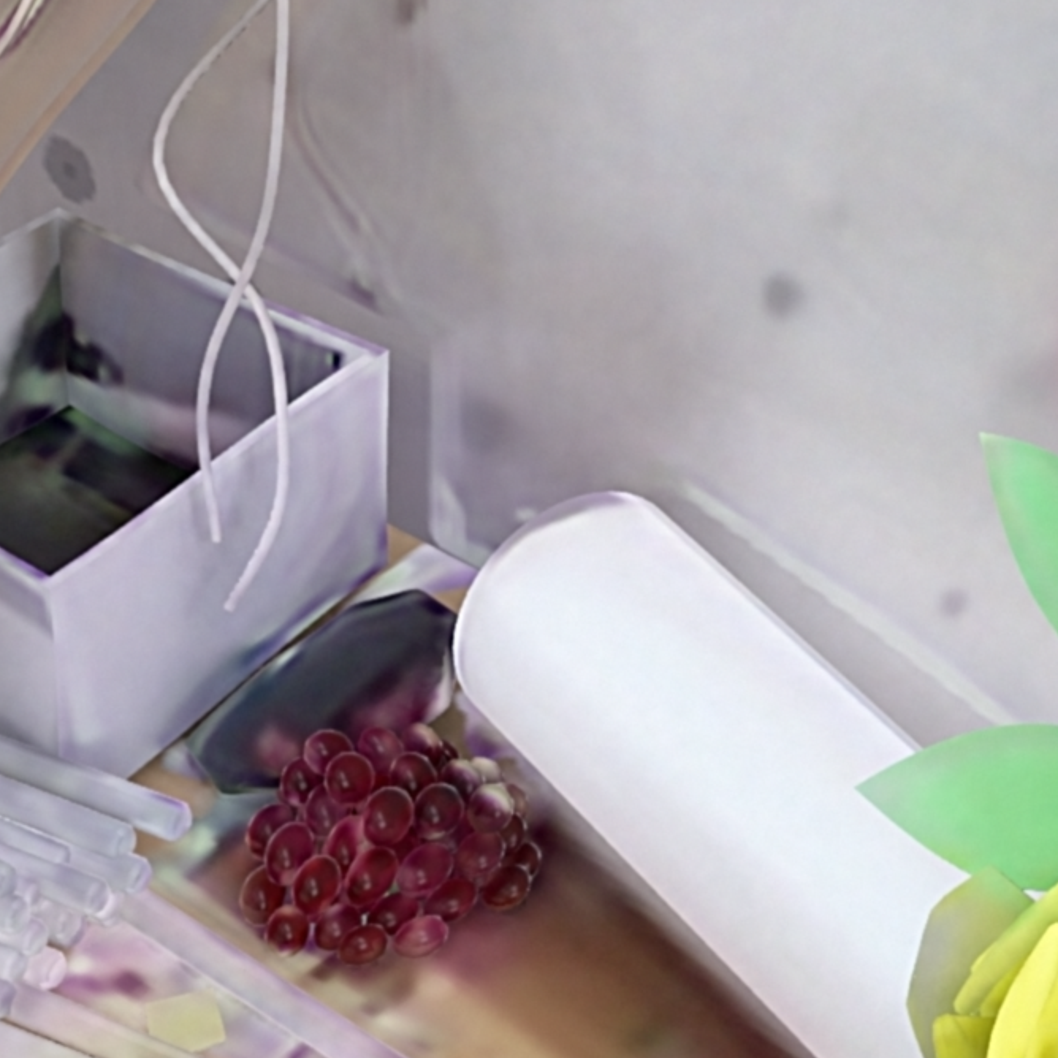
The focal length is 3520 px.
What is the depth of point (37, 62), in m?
0.572
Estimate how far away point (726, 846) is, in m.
0.587
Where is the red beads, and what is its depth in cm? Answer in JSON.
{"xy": [445, 827], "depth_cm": 62.9}
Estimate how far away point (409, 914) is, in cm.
62.1
